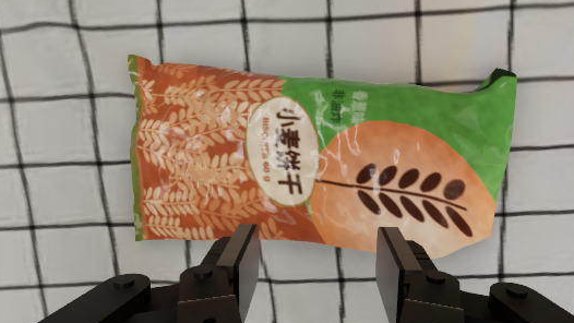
Q: Could you estimate how far the surface at (168, 308) is from the camera (inches)? Reply in plain English.
A: 4.2 inches, roughly.
Q: what depth is the surface at (432, 145) at
(Unit: inches) Reply in plain English.
A: About 8.0 inches from the camera.
Q: distance the surface at (168, 308) and the surface at (344, 146)
(Unit: inches) Reply in plain English.
A: Somewhere around 4.8 inches.
Q: Taking depth into account, what's the distance between the surface at (458, 207) and the surface at (145, 154) (inches)? Reply in plain English.
A: Best guess: 6.6 inches.
